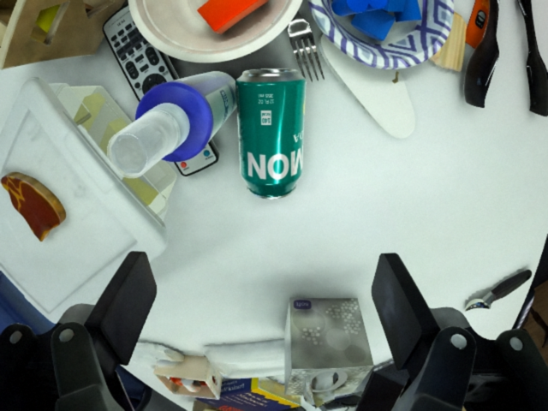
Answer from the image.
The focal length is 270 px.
Q1. Where does the metal fork at 303,31 sit, left or right, with respect to the gripper?
A1. right

Q2. Report fingertip-to-spray bottle at 182,101 range.
A2. 9.9 cm

Q3. Pick whichever of the cube tissue box at 341,339 and the tissue at 317,384 is closer to the fingertips.
A3. the cube tissue box

